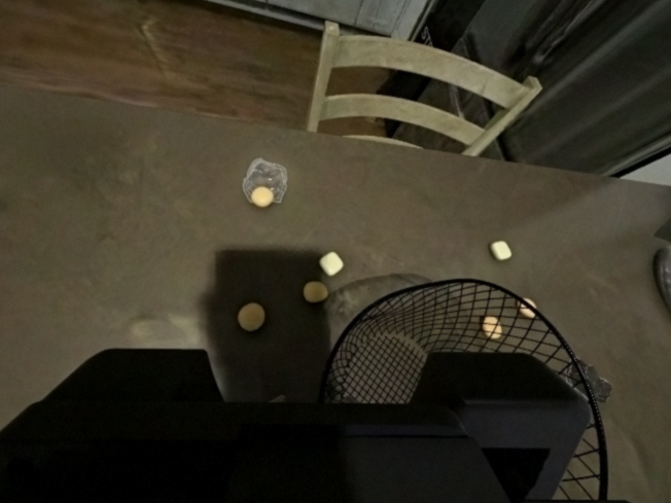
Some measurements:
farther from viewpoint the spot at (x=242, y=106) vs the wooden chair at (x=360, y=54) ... The spot at (x=242, y=106)
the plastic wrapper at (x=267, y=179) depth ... 296 mm
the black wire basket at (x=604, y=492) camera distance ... 178 mm
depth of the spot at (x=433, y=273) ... 332 mm
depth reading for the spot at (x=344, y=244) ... 308 mm
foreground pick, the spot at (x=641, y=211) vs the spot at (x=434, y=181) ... The spot at (x=434, y=181)
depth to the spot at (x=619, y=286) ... 427 mm
